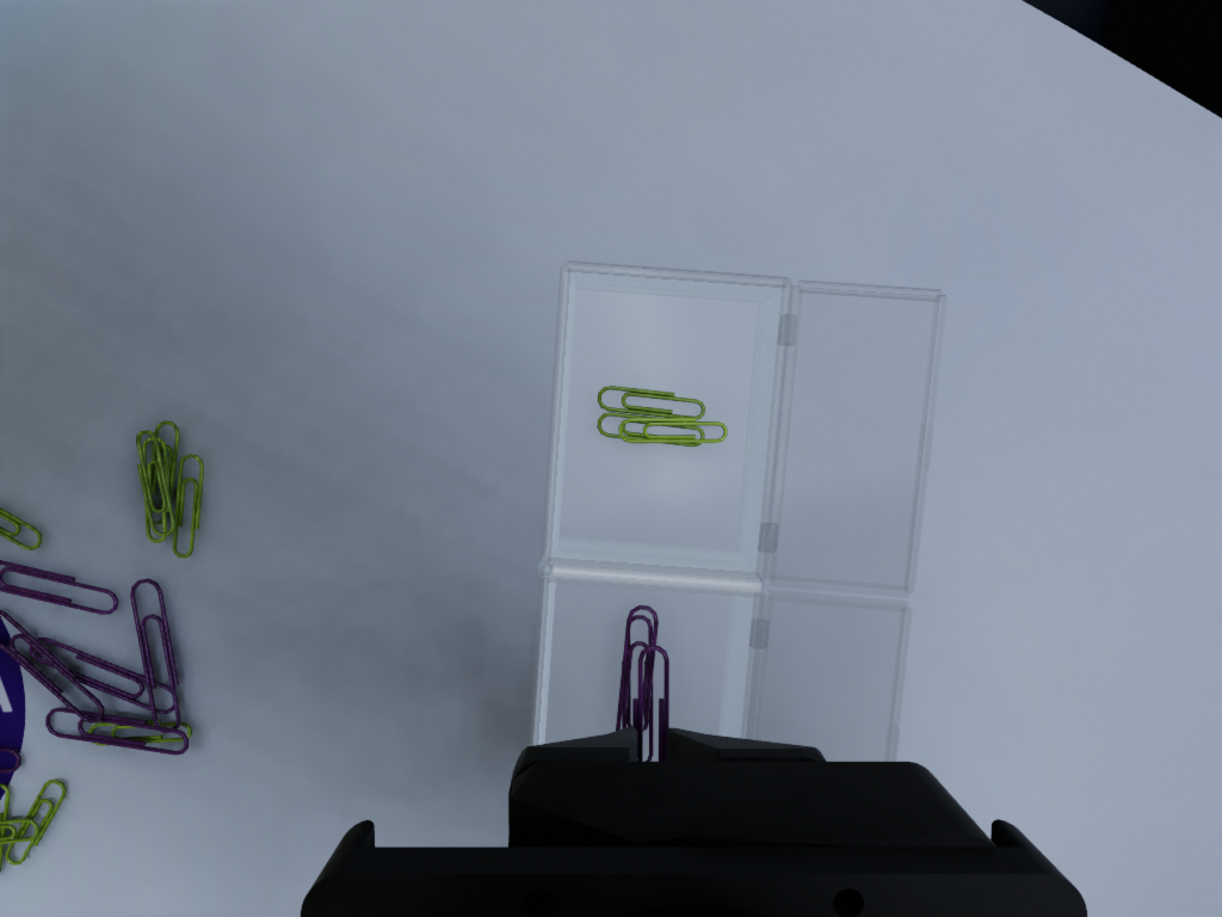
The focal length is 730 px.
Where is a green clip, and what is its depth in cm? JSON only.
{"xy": [649, 410], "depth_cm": 21.9}
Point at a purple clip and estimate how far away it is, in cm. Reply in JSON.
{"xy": [636, 718], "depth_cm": 19.5}
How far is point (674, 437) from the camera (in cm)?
21.8
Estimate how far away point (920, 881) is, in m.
0.094
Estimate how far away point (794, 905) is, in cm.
9.4
